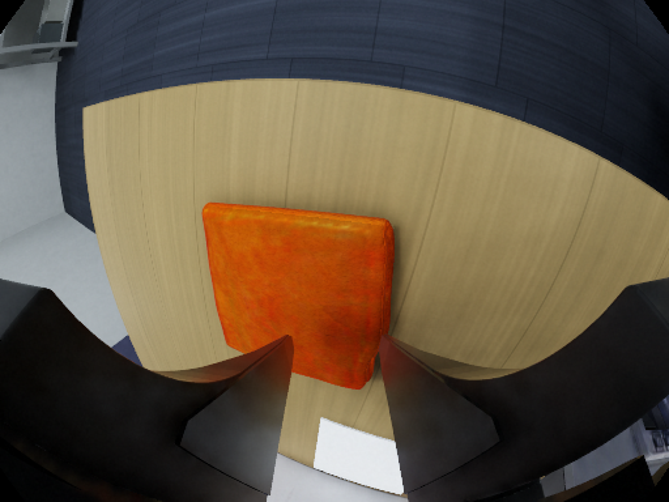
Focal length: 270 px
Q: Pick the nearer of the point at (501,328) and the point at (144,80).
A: The point at (501,328).
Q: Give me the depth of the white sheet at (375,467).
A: Roughly 21.4 cm.
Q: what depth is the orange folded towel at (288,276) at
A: Roughly 13.2 cm.
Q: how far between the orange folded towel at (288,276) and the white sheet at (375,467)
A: Roughly 22.9 cm.
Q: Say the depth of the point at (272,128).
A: Roughly 12.1 cm.
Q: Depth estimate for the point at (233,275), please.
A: Roughly 14.8 cm.
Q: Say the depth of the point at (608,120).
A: Roughly 30.8 cm.
